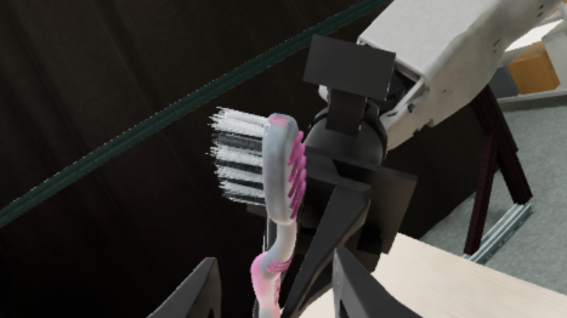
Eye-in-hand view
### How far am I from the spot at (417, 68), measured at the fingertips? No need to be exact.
approximately 0.24 m

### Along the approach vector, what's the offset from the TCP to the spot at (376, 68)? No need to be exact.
approximately 0.10 m

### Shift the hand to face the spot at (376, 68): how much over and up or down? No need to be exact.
right by 0.05 m; up by 0.03 m

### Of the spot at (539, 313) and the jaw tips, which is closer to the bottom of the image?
the spot at (539, 313)

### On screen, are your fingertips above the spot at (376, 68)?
no

